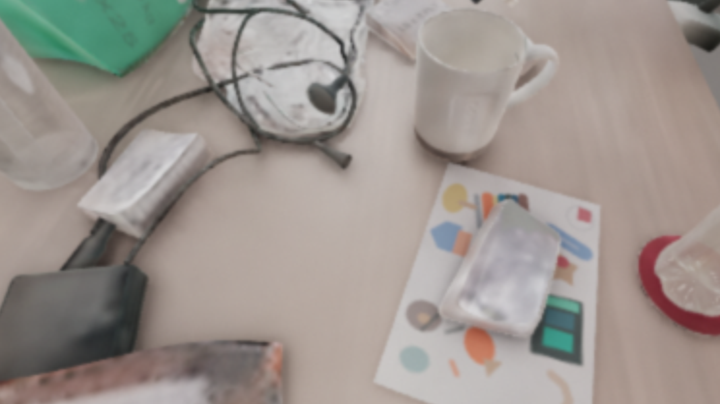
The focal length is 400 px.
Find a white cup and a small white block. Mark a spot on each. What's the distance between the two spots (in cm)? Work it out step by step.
White cup: pixel (479, 47), depth ≈ 36.7 cm
Small white block: pixel (184, 155), depth ≈ 34.4 cm
Gap across the image ≈ 27.9 cm
Depth gap = 36.7 - 34.4 = 2.3 cm
Straight-line distance = sqrt(gap across the image^2 + depth gap^2) = sqrt(27.9^2 + 2.3^2) = 28.0 cm
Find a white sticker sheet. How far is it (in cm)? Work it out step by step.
Pixel: (513, 381)
Opposite edges: (412, 272), (593, 334)
Apparent size = sqrt((593 - 412)^2 + (334 - 272)^2) = 191 px
Actual size ≈ 14.7 cm
Distance from the camera = focal length * actual size / apparent size = 400 * 14.7 / 191 = 30.8 cm
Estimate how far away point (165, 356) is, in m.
0.250
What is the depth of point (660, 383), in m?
0.291
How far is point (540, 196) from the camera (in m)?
0.372
